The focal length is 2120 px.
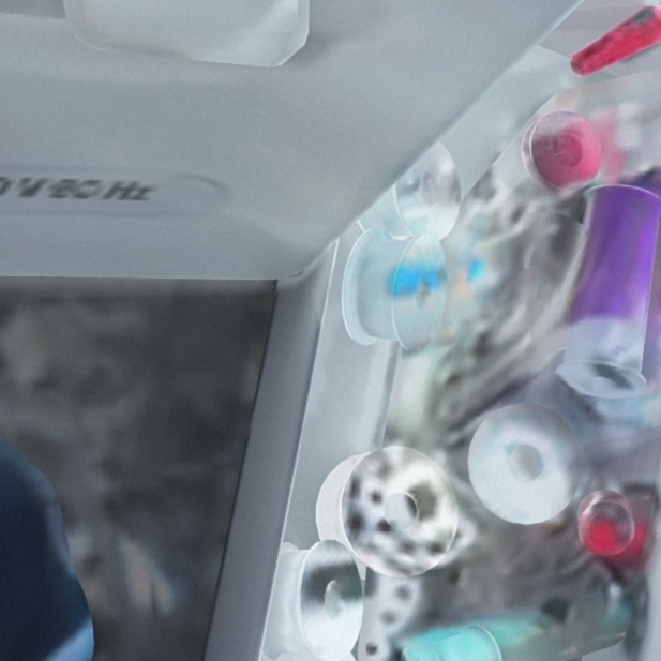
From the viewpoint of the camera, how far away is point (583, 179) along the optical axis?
37.3cm

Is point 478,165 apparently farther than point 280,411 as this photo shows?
Yes

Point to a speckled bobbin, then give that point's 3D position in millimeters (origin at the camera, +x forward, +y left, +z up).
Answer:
(430, 534), at (352, -17, -34)

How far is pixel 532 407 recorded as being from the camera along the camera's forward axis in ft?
1.170

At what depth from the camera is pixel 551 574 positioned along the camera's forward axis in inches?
14.13

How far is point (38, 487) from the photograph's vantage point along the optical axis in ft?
1.113

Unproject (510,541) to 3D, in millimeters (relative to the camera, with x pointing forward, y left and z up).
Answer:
(358, -30, -36)

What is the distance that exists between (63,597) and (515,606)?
0.078m

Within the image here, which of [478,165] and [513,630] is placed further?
[478,165]

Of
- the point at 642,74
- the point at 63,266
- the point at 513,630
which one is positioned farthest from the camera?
the point at 642,74

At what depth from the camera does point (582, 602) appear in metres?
0.360

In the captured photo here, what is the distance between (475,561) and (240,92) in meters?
0.117

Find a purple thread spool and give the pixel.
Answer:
(605, 354)

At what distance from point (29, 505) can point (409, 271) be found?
7.1cm

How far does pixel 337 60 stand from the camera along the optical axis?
0.261 meters

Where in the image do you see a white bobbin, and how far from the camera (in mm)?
[525,447], 357 mm

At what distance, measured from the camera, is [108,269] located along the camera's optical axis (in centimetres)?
33.4

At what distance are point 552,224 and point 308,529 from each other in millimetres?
68

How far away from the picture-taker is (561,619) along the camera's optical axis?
35.8 cm

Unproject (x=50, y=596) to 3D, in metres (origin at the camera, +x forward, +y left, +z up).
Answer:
(0.327, 0.043, -0.041)
